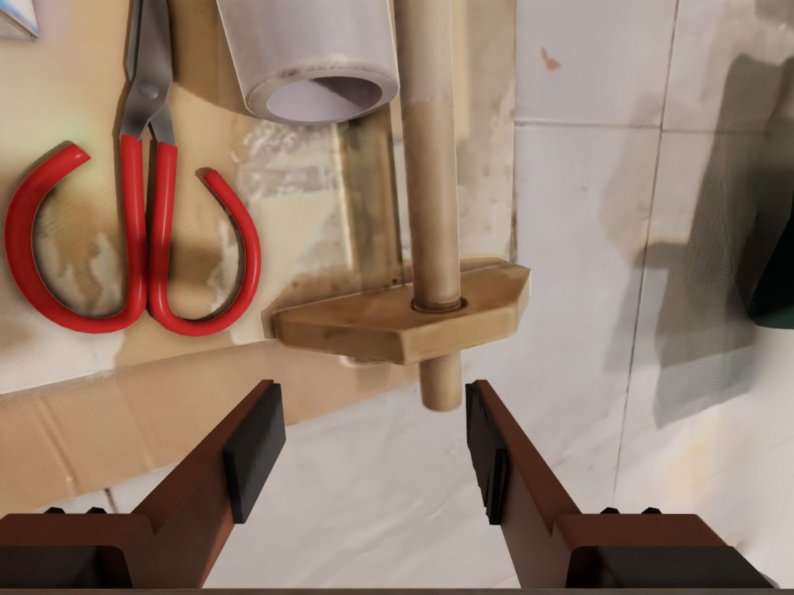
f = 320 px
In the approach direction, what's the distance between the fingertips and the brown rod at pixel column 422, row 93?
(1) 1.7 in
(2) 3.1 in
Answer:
(2) 3.1 in
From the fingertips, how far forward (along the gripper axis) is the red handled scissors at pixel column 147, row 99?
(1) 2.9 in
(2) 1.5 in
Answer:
(1) 2.9 in
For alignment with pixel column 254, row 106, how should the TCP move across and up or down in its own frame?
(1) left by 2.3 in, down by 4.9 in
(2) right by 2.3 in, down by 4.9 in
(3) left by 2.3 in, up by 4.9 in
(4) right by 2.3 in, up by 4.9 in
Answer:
(3) left by 2.3 in, up by 4.9 in
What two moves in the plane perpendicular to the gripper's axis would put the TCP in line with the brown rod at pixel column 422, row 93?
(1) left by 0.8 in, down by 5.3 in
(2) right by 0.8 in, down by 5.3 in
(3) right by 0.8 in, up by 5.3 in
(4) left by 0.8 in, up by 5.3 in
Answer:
(3) right by 0.8 in, up by 5.3 in
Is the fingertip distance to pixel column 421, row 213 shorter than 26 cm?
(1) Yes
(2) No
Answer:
(1) Yes
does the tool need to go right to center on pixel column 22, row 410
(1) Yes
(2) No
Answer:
(2) No
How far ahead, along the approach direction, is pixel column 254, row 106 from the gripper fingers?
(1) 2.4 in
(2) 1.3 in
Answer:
(1) 2.4 in
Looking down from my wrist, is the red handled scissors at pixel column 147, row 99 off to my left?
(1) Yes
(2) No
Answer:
(1) Yes
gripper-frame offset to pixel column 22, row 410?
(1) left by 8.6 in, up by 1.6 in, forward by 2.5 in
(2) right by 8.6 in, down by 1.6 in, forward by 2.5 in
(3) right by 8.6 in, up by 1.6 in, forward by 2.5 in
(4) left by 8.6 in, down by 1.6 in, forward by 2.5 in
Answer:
(4) left by 8.6 in, down by 1.6 in, forward by 2.5 in
